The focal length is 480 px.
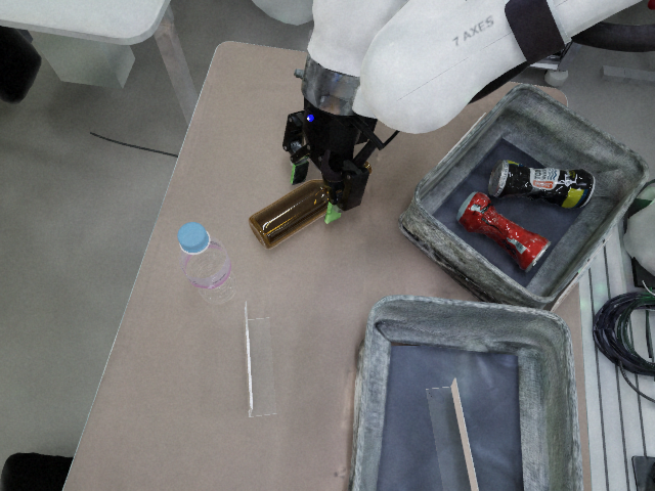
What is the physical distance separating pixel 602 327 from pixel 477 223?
11.85 inches

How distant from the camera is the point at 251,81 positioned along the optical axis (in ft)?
2.63

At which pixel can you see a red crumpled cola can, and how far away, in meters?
(508,234), 0.639 meters

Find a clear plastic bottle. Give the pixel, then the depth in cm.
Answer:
[207,272], 53.1 cm

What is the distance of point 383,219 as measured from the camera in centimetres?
69.9

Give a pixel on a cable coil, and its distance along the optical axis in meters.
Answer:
(607, 326), 0.767 meters

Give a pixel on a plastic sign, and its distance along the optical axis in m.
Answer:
[263, 403], 0.587 m

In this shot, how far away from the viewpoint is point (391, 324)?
0.62 m

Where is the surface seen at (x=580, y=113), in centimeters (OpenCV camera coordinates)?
(100.4, -52.5, 189.3)

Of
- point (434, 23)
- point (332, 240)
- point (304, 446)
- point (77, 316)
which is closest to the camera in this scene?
point (434, 23)

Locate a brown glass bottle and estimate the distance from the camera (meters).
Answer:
[309,197], 0.650 meters

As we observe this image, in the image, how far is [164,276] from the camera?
654 millimetres

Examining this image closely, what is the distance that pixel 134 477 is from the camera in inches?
21.72

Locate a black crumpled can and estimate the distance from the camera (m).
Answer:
(510,175), 0.666 m

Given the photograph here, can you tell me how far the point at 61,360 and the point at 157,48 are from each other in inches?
50.46

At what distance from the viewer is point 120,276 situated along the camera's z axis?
156.0cm

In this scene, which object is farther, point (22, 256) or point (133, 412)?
point (22, 256)

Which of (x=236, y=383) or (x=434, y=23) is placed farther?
(x=236, y=383)

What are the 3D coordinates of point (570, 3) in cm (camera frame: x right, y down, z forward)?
(16.4, -16.3, 32.1)

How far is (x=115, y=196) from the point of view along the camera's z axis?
1682 millimetres

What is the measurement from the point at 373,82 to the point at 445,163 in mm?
277

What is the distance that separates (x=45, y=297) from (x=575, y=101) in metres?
2.07

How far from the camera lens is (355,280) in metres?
0.66
